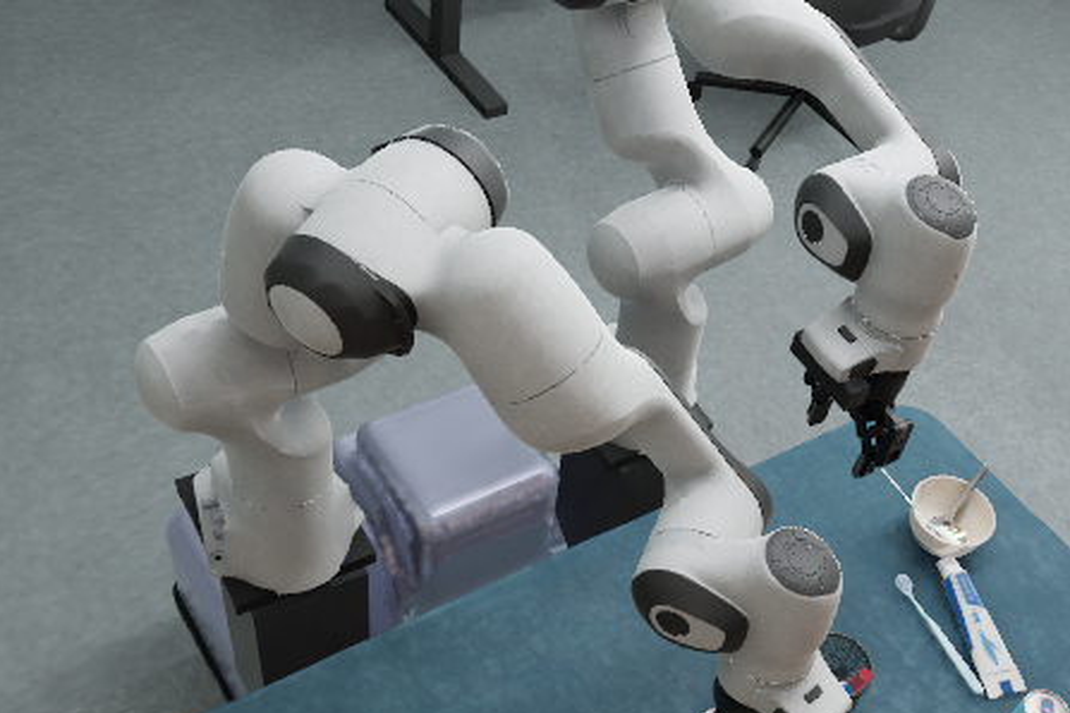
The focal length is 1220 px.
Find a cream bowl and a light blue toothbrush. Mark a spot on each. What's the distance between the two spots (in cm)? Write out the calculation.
Cream bowl: pixel (934, 503), depth ≈ 168.6 cm
Light blue toothbrush: pixel (958, 663), depth ≈ 152.5 cm
Offset across the image ≈ 19.1 cm
Depth offset = 168.6 - 152.5 = 16.1 cm
Total distance = √(offset across the image² + depth offset²) = √(19.1² + 16.1²) = 25.0 cm
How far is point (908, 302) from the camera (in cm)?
111.2
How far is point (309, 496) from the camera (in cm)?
132.7
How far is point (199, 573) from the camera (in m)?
1.83
